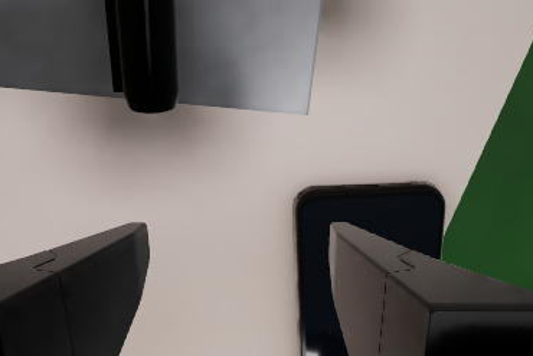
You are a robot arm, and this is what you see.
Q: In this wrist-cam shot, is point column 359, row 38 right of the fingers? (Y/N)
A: Y
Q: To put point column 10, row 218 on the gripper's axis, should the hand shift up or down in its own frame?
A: It's down.
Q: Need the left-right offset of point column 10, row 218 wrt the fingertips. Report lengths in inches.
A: Estimate: 4.8in to the left.
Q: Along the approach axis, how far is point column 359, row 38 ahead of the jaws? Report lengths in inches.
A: 5.9in along the approach axis.
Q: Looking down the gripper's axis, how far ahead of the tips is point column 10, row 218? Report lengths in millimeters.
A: It's 149mm.
